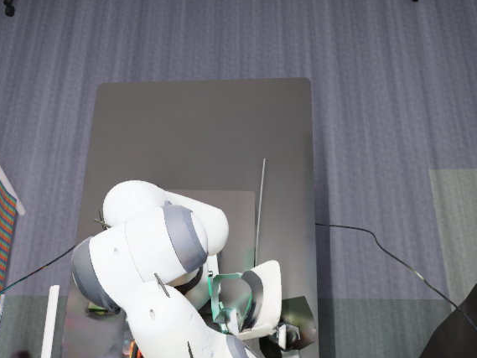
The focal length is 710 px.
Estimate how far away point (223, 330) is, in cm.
166.7
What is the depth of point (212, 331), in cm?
114.8
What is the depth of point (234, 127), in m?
2.022
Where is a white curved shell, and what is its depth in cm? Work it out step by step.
Pixel: (266, 281)
Endpoints: (244, 271), (249, 339)
Apparent span = √((249 − 244)² + (339 − 271)²) = 68 px
True span ≈ 14.9 cm
Depth = focal length × true span / apparent span = 710 × 14.9 / 68 = 155.6 cm
